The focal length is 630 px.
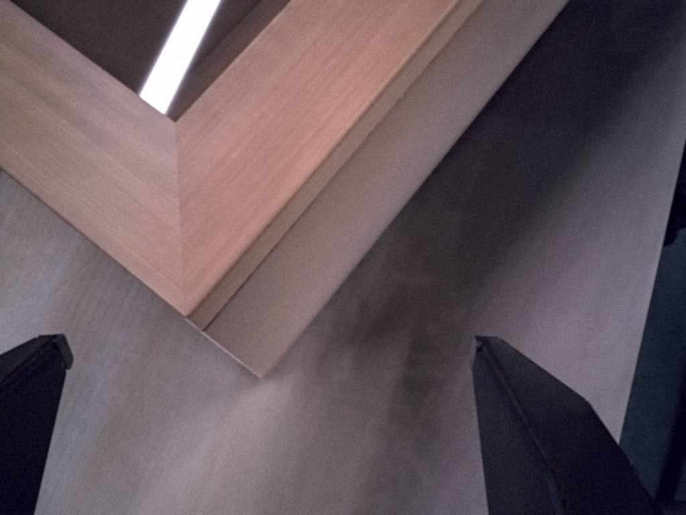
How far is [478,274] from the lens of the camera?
7.24 inches

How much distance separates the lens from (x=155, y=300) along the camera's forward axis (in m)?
0.18

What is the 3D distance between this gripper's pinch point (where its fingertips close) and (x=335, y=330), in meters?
0.09

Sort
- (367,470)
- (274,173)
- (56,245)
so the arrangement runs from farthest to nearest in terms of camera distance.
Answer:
(56,245) > (367,470) > (274,173)

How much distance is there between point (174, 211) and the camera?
0.10 meters

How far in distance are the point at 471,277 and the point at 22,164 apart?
0.405 feet

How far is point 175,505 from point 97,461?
25 mm

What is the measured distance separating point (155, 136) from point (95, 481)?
0.360ft

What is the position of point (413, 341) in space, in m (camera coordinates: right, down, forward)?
(0.020, 0.024, 0.178)

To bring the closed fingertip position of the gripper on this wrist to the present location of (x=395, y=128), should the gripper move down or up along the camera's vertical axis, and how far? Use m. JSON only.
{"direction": "up", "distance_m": 0.039}

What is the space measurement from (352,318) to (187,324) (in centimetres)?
4.8

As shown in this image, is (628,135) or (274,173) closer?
(274,173)

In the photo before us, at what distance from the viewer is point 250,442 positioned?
0.17 meters

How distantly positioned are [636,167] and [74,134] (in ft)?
0.53

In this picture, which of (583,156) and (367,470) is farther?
(583,156)

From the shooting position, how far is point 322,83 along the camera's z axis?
105 mm

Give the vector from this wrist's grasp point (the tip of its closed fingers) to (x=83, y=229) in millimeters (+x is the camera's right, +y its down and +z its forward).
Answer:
(-30, -17, 10)

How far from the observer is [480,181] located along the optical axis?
193 millimetres

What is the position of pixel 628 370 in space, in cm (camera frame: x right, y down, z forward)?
(8.0, 3.2, 17.5)

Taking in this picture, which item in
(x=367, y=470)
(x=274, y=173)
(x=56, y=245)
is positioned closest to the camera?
(x=274, y=173)

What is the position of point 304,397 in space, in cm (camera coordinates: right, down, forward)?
(-1.1, 3.9, 17.4)

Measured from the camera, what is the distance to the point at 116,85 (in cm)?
10.6

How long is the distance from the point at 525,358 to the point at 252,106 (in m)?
0.06

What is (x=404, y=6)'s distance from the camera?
10.9 centimetres

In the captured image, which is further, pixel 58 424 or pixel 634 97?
pixel 634 97

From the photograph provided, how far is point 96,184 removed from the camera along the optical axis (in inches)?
3.95

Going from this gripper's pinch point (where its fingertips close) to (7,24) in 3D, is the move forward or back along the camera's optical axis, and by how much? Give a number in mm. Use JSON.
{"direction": "forward", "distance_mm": 21}
